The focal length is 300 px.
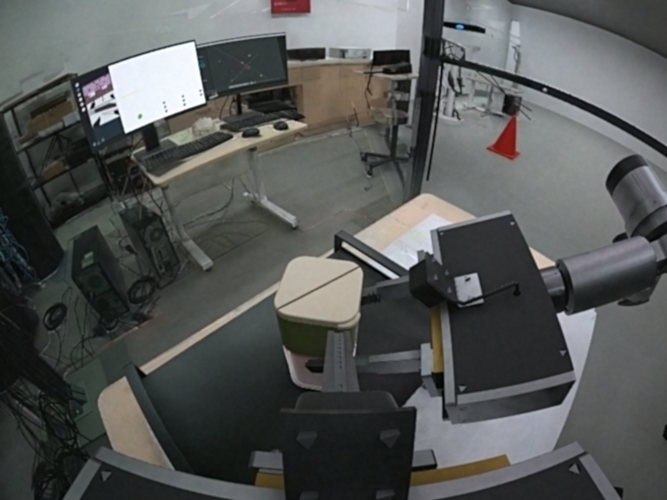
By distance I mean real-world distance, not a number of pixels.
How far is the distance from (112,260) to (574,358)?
194.9cm

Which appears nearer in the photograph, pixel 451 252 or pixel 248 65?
pixel 451 252

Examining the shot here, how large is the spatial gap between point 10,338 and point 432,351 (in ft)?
4.11

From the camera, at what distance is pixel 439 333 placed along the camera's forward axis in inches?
7.13

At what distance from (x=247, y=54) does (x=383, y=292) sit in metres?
1.59

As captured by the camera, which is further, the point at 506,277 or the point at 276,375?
the point at 276,375

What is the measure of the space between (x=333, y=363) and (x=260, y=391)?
17.1cm

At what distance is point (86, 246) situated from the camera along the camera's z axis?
3.750 ft

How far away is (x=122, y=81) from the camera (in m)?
0.91

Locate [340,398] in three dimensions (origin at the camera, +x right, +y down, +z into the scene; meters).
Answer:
(0.002, 0.035, 0.064)

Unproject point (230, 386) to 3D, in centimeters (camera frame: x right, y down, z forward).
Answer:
(-10.5, 14.0, 27.0)

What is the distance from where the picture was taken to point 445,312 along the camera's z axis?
187 mm

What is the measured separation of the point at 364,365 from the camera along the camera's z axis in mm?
202

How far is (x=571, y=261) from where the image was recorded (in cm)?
16.2

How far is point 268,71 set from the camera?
4.682ft

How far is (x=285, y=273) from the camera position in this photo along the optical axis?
21.9 cm

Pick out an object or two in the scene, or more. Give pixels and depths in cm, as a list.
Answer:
- keyboard (182,153): 116.1 cm
- monitor (131,102): 98.8 cm
- computer (99,273): 109.4 cm
- desk (175,177): 103.0 cm

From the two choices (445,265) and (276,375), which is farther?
(276,375)
